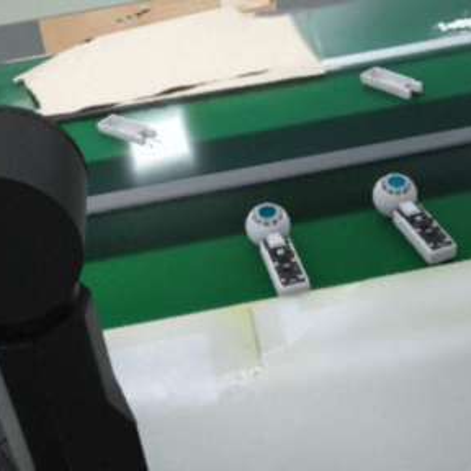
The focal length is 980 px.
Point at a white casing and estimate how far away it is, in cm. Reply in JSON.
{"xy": [131, 128], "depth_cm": 181.0}
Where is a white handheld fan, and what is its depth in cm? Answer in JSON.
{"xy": [424, 233], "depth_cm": 140.0}
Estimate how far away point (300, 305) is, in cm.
133.1
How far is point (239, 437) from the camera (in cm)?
114.6
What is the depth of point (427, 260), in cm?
138.3
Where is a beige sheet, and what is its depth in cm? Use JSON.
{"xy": [205, 44], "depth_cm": 205.4}
